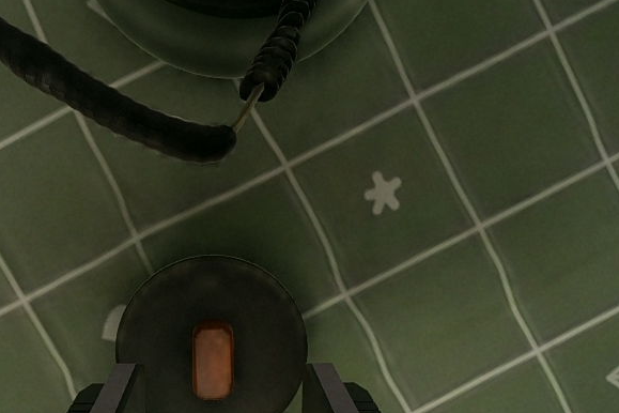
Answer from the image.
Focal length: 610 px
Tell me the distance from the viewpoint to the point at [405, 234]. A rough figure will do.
about 8 inches
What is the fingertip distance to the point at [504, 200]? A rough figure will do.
about 5 inches
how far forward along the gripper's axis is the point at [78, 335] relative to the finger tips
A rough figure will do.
about 2 inches
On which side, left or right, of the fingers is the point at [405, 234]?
right
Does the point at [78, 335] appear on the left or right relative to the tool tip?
left
